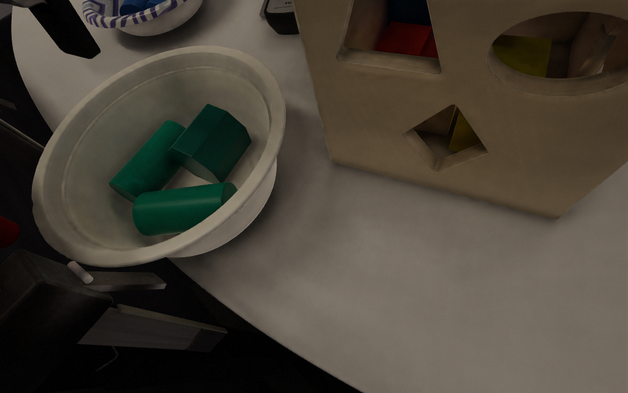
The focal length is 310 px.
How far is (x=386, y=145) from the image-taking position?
0.181 meters

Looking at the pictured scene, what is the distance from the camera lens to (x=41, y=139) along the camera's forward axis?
4.964 feet

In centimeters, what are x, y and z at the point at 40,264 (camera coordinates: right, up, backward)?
(-9.2, -2.3, -10.6)

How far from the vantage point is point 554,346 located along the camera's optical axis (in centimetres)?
15.0

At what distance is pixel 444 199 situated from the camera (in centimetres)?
19.4

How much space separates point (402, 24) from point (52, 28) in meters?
0.197

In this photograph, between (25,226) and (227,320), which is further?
(25,226)

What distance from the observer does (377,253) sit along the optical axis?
0.612 ft

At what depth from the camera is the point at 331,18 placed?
4.89 inches

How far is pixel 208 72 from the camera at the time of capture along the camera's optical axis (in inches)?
8.64

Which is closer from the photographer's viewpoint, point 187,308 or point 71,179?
point 71,179

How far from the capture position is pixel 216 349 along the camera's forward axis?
0.478 m

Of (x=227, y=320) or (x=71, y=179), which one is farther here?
(x=227, y=320)

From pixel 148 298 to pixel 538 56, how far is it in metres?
1.153

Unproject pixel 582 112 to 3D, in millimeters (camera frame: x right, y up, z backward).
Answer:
(99, 31, -115)

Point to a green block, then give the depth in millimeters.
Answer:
(209, 155), 202 millimeters

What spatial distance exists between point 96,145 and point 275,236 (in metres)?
0.139

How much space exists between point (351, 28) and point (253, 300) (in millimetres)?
162
